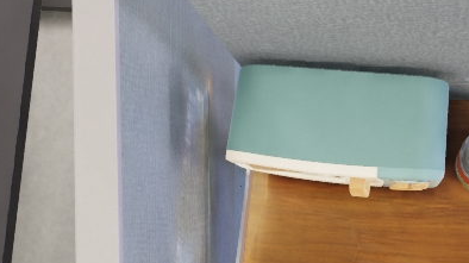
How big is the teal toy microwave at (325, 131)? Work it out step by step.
Actual span ≈ 22.8 cm
Endpoints: (231, 124), (446, 140)
Apparent span = √((446 - 231)² + (140 - 124)²) = 216 px
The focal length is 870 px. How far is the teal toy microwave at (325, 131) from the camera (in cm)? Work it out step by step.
Distance from the camera = focal length × actual span / apparent span = 870 × 22.8 / 216 = 91.8 cm
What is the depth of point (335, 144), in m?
0.92
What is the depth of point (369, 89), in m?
0.92
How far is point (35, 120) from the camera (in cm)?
188.8
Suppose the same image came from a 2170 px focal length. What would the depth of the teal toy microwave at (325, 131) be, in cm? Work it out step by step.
Distance from the camera = focal length × actual span / apparent span = 2170 × 22.8 / 216 = 229.1 cm
